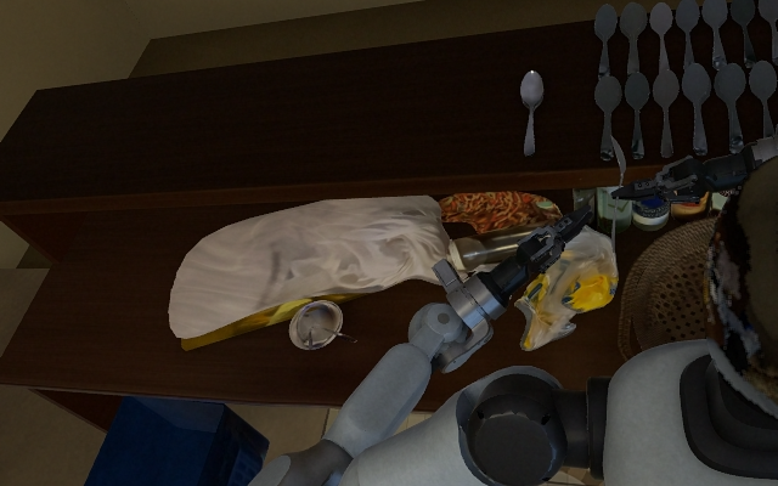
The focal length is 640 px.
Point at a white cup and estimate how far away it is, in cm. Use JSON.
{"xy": [330, 310], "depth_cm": 149.4}
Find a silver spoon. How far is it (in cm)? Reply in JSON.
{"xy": [531, 78], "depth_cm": 125.8}
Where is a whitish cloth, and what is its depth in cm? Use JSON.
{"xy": [326, 236], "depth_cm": 143.7}
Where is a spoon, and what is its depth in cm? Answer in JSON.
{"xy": [609, 16], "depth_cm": 131.9}
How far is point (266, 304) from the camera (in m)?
1.487
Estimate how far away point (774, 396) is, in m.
0.376
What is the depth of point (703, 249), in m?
1.320
